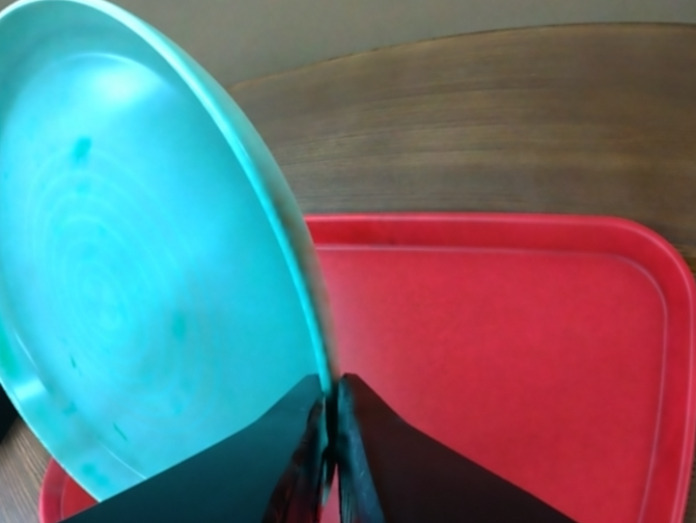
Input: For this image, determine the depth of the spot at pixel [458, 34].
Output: 39.1 cm
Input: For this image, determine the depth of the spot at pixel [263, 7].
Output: 44.0 cm
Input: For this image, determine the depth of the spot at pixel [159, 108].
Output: 9.3 cm
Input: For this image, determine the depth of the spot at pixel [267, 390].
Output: 10.9 cm
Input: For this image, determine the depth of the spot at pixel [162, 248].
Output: 10.7 cm
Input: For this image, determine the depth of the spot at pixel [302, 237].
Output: 7.4 cm
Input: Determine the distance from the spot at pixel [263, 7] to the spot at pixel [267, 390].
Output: 46.3 cm
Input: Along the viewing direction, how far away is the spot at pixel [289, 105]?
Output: 45.1 cm
